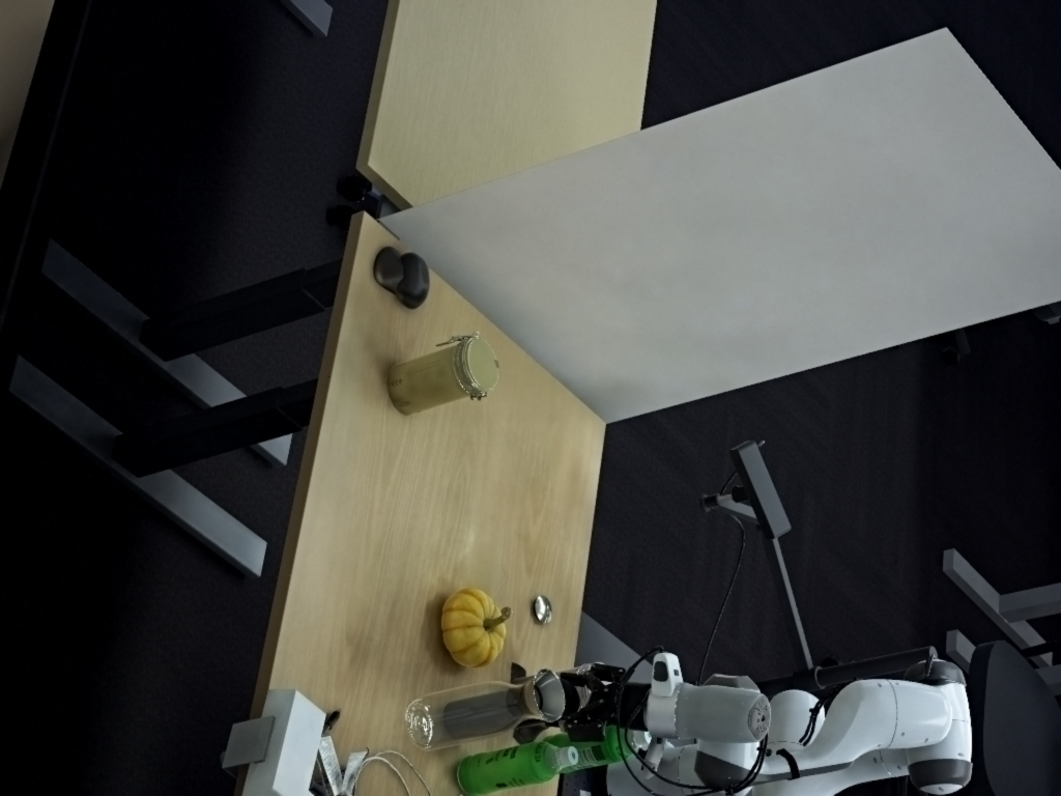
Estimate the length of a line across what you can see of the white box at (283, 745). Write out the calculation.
Physical size ≈ 13.1 cm
Opposite edges: (231, 733), (316, 753)
Size in the image = sqrt((316 - 231)^2 + (753 - 733)^2) = 87 px
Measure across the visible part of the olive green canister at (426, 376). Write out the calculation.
Physical size ≈ 18.9 cm
Opposite edges: (386, 385), (498, 361)
Size in the image = sqrt((498 - 386)^2 + (385 - 361)^2) = 115 px
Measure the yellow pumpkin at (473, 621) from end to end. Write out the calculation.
Physical size ≈ 12.3 cm
Opposite edges: (462, 664), (482, 592)
Size in the image = sqrt((482 - 462)^2 + (664 - 592)^2) = 75 px
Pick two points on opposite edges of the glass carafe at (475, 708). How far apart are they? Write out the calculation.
Physical size ≈ 8.8 cm
Opposite edges: (470, 684), (482, 739)
Size in the image = sqrt((482 - 470)^2 + (739 - 684)^2) = 56 px
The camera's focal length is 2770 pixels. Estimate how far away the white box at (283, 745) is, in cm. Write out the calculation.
Distance = focal length * physical size / size in the image = 2770 * 13.1 / 87 = 417.1 cm
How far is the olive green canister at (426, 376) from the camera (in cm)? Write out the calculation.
Distance = focal length * physical size / size in the image = 2770 * 18.9 / 115 = 455.2 cm
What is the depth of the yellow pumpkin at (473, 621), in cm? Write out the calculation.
Distance = focal length * physical size / size in the image = 2770 * 12.3 / 75 = 454.3 cm
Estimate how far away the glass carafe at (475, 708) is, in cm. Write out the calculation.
Distance = focal length * physical size / size in the image = 2770 * 8.8 / 56 = 435.3 cm
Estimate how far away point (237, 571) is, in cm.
540.8
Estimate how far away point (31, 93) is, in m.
5.233
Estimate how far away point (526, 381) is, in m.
4.892
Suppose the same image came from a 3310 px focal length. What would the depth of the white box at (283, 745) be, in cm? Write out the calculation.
Distance = focal length * physical size / size in the image = 3310 * 13.1 / 87 = 498.4 cm
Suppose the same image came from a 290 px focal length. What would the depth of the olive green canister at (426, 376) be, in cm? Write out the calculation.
Distance = focal length * physical size / size in the image = 290 * 18.9 / 115 = 47.7 cm
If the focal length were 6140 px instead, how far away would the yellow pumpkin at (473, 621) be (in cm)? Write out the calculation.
Distance = focal length * physical size / size in the image = 6140 * 12.3 / 75 = 1007.0 cm
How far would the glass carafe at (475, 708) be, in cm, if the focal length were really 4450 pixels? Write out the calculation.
Distance = focal length * physical size / size in the image = 4450 * 8.8 / 56 = 699.3 cm
